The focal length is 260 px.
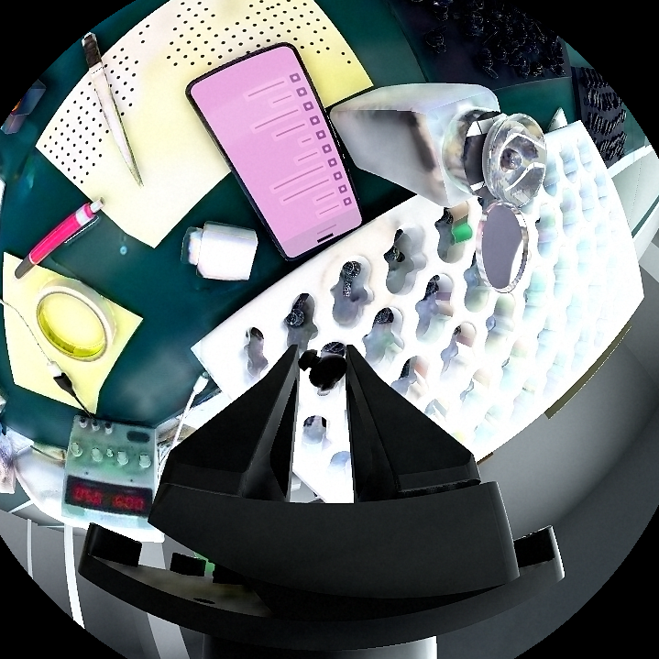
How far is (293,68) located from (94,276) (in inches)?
8.68

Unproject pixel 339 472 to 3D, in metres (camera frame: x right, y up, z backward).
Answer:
(0.012, -0.159, -0.262)

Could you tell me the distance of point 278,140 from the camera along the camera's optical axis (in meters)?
0.140

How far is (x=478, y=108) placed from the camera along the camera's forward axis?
68mm

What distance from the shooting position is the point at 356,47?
0.354 ft

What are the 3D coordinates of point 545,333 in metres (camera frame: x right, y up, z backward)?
(0.230, -0.003, -0.212)

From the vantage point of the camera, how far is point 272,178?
15.8 cm

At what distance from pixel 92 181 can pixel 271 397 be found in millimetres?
200

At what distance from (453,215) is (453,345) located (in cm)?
12.3

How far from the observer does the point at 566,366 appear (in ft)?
0.655

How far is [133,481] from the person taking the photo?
222mm

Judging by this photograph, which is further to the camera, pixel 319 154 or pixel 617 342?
pixel 617 342

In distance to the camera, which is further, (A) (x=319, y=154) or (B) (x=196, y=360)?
(B) (x=196, y=360)

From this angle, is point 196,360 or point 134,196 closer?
point 134,196

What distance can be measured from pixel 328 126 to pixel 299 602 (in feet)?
0.714

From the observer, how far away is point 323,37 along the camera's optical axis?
0.097 metres

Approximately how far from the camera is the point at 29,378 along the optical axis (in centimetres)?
17.0

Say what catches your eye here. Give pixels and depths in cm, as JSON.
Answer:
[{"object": "black earbud", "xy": [324, 366], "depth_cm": 10.4}, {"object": "smartphone", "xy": [247, 96], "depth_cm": 11.2}, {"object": "bottle", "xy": [423, 143], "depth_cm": 8.6}]
